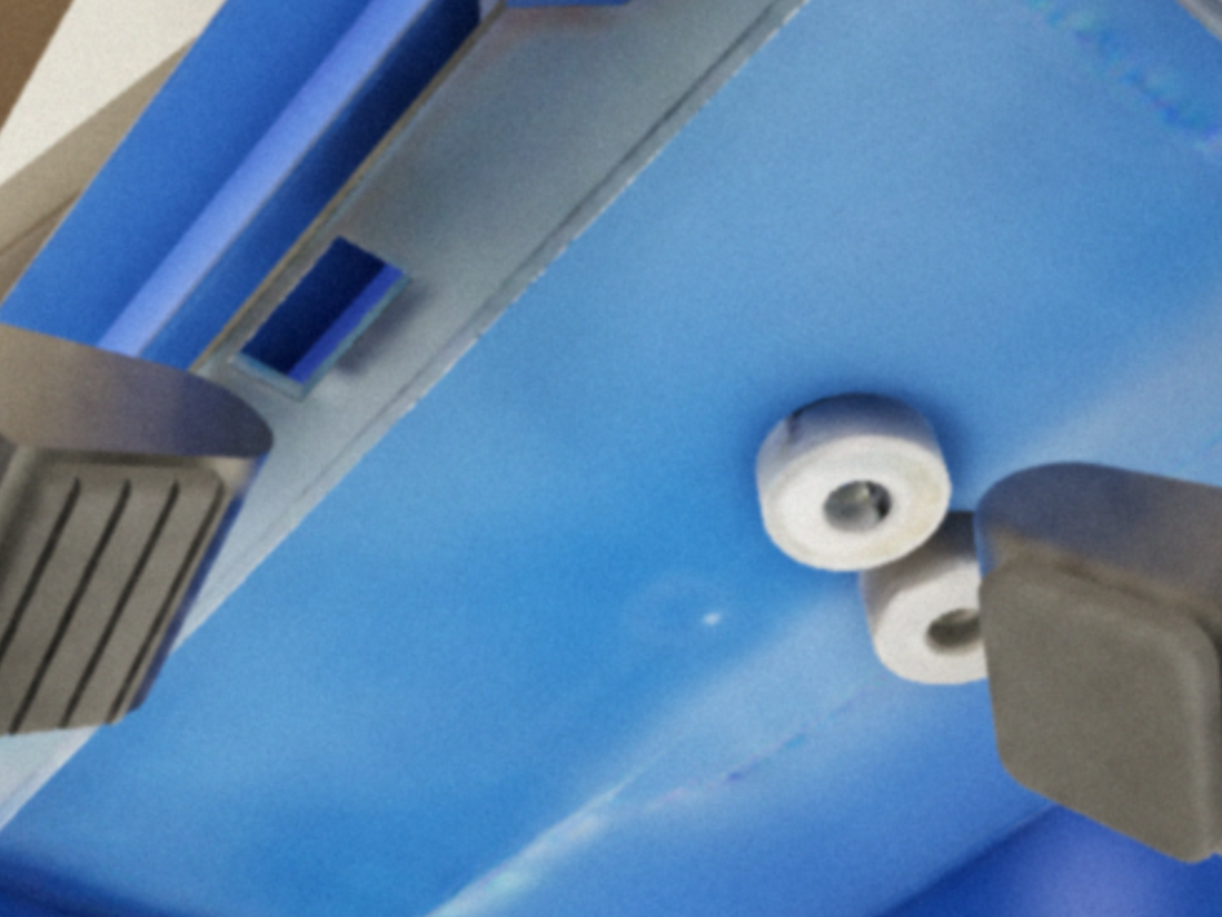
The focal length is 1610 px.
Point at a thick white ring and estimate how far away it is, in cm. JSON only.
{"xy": [847, 519], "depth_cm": 32.4}
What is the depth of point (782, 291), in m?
0.300
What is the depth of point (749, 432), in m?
0.322
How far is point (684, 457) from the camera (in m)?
0.326
